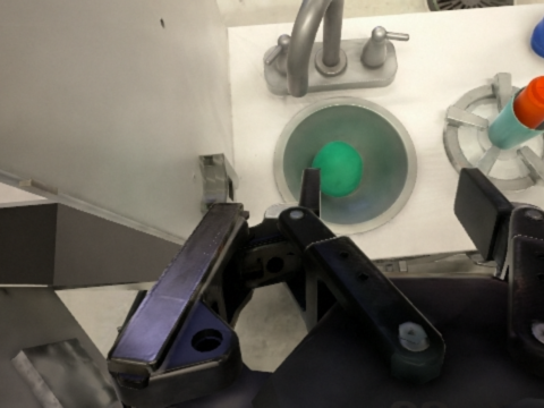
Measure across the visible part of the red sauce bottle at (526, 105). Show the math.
Real span ≈ 3.4 cm
Endpoints: (516, 96), (543, 120)
Apparent span = √((543 - 516)² + (120 - 96)²) = 36 px
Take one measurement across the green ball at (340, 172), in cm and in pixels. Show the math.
Real span ≈ 6.5 cm
Endpoints: (329, 142), (348, 194)
Apparent span = √((348 - 329)² + (194 - 142)²) = 55 px
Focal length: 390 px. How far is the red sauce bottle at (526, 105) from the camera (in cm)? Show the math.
Distance from the camera = focal length · real span / apparent span = 390 · 3.4 / 36 = 36.8 cm
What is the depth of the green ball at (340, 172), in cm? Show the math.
Distance from the camera = focal length · real span / apparent span = 390 · 6.5 / 55 = 46.1 cm
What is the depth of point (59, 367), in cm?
37.3
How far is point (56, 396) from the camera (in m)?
0.34
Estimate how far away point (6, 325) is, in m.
0.37
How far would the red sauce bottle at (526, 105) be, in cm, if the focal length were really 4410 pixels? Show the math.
Distance from the camera = focal length · real span / apparent span = 4410 · 3.4 / 36 = 416.5 cm
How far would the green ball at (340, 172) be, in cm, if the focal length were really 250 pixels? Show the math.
Distance from the camera = focal length · real span / apparent span = 250 · 6.5 / 55 = 29.5 cm
